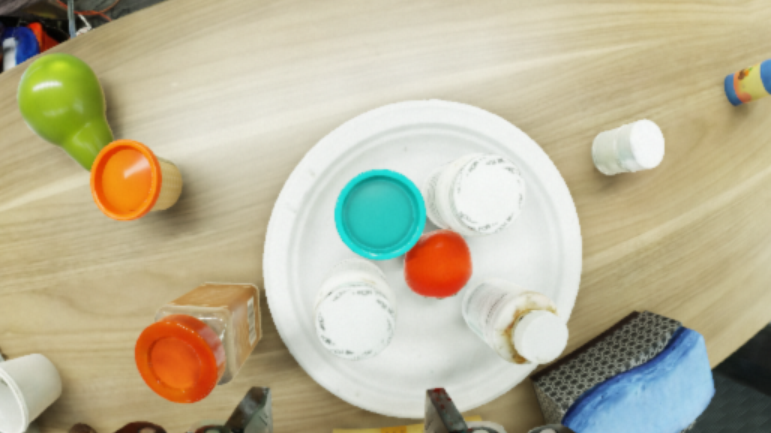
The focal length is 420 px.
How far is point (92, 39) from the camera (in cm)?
29.7
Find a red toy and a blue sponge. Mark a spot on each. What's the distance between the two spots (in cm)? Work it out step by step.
Red toy: pixel (449, 270), depth ≈ 23.2 cm
Blue sponge: pixel (663, 411), depth ≈ 18.4 cm
Gap across the image ≈ 17.9 cm
Depth gap = 23.2 - 18.4 = 4.8 cm
Straight-line distance = √(gap across the image² + depth gap²) = √(17.9² + 4.8²) = 18.5 cm
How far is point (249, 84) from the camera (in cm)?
29.2
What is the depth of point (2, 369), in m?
0.207
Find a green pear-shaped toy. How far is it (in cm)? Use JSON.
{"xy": [51, 110], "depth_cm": 23.1}
